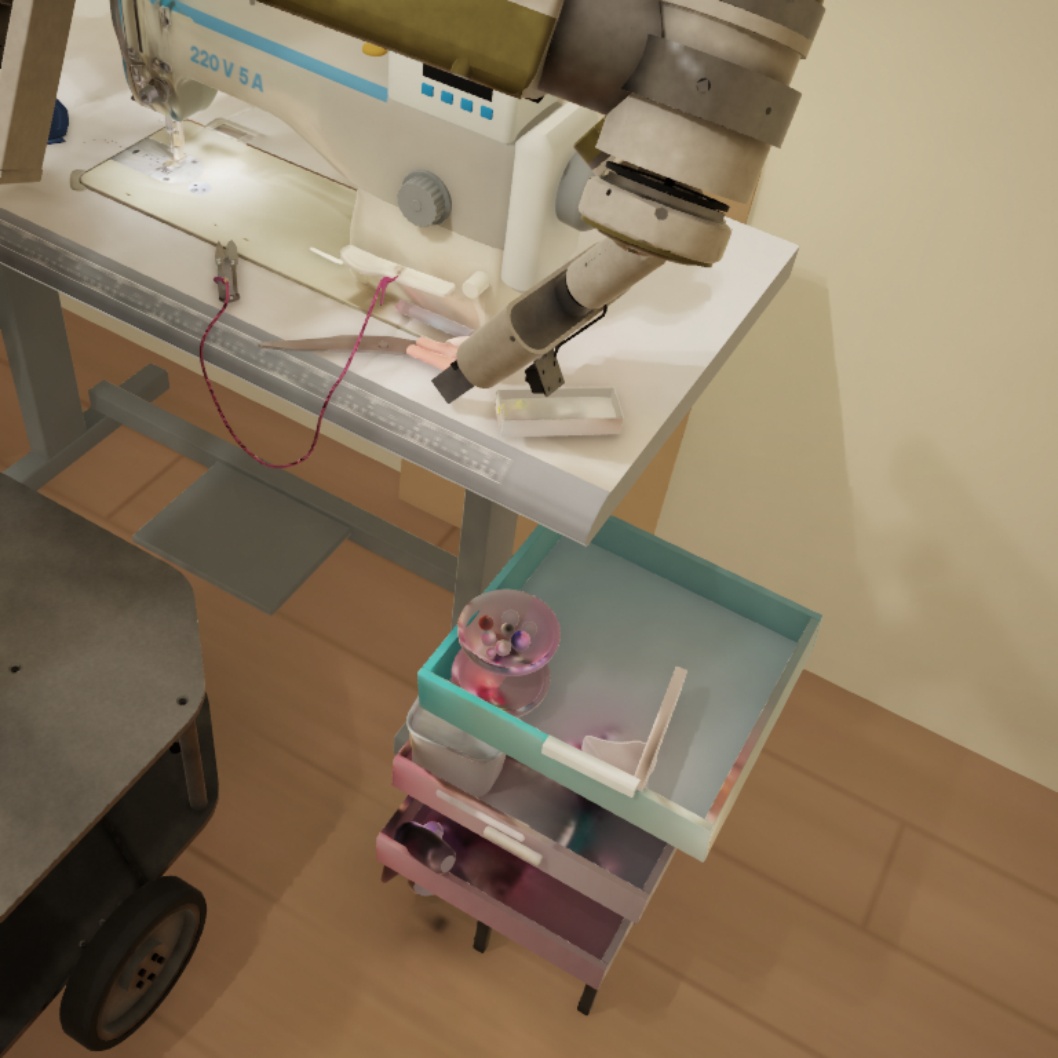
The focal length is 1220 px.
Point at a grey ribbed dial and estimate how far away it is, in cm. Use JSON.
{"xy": [431, 207], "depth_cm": 111.7}
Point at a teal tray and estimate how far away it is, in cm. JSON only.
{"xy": [671, 708], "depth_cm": 115.3}
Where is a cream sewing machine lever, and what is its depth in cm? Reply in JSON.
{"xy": [380, 265], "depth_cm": 117.6}
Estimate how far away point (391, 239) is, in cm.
118.8
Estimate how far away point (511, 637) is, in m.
1.190
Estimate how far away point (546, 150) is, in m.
1.045
